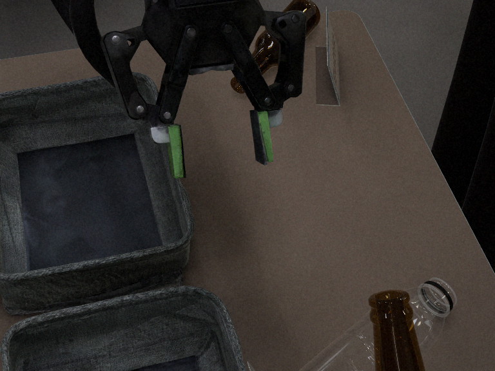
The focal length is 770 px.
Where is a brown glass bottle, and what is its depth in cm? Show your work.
Pixel: (391, 315)
Opposite edges: (373, 333), (415, 329)
Size in the image = √((415 - 373)² + (333 - 329)²) = 42 px
Actual size ≈ 2.6 cm
Distance from the camera = focal length · actual size / size in the image = 770 · 2.6 / 42 = 47.7 cm
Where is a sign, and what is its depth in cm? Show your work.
Pixel: (330, 95)
Opposite edges: (326, 6), (328, 105)
Size in the image = √((328 - 326)² + (105 - 6)²) = 99 px
Actual size ≈ 14.2 cm
Distance from the camera = focal length · actual size / size in the image = 770 · 14.2 / 99 = 110.4 cm
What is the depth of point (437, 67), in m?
2.381
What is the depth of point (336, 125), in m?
1.051
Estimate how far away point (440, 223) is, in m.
0.954
